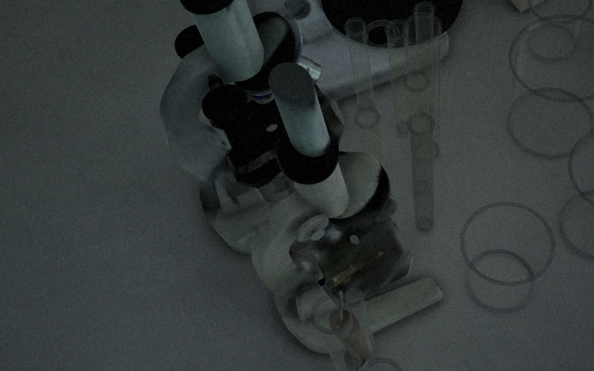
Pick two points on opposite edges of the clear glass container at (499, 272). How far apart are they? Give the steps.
Actual span ~ 6.3 cm
Edges: (461, 231), (539, 276)
Span in the image = sqrt((539 - 461)**2 + (276 - 231)**2) = 90 px
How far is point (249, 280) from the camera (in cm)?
64.4
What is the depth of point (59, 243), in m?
0.694
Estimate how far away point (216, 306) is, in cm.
63.7
